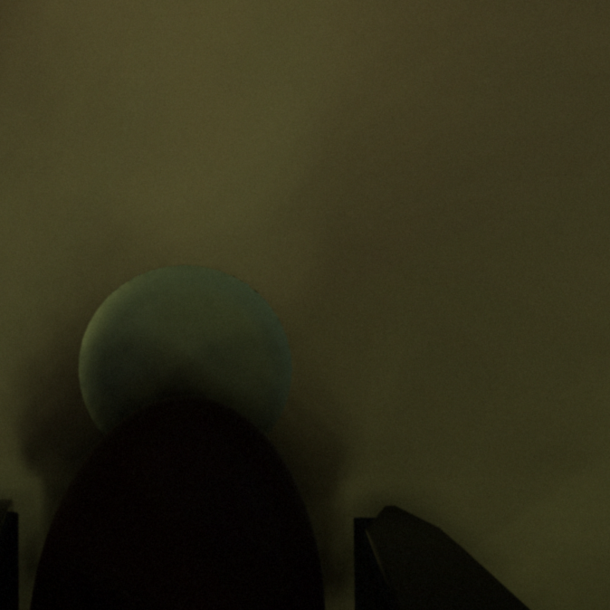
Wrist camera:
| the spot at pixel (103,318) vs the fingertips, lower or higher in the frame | higher |
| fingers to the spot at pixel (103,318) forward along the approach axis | 0.8 cm |
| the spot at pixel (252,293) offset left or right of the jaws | right 1.1 cm |
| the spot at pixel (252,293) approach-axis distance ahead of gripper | 0.8 cm |
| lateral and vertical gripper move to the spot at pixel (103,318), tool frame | left 1.3 cm; up 3.6 cm |
